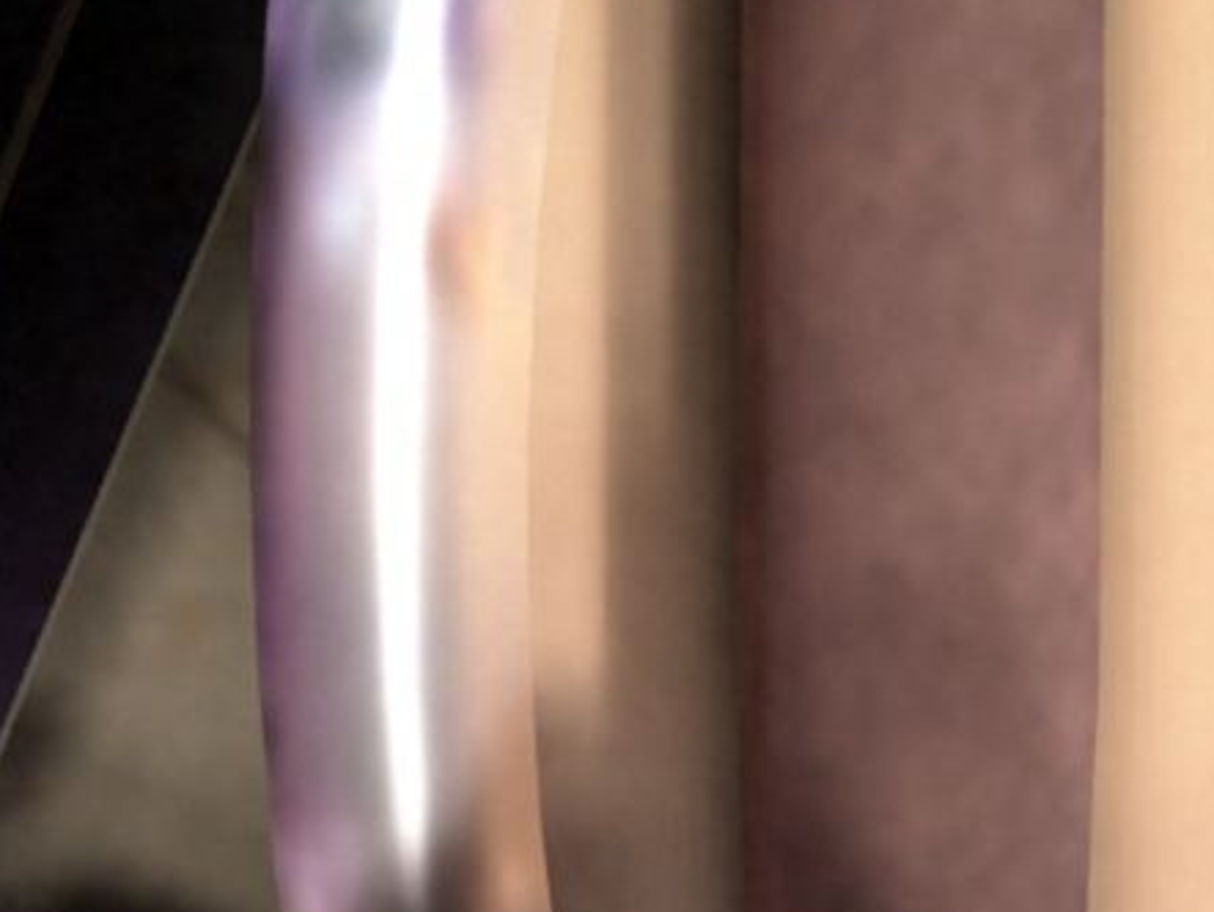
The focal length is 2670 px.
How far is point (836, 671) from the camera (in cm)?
12.5
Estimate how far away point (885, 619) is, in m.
0.124
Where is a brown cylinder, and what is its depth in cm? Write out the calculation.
Location: (979, 75)
Edges: (736, 646), (1098, 649)
Apparent size = √((1098 - 736)² + (649 - 646)²) = 362 px
Physical size ≈ 1.7 cm
Depth = focal length × physical size / apparent size = 2670 × 1.7 / 362 = 12.5 cm
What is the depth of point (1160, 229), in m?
0.130
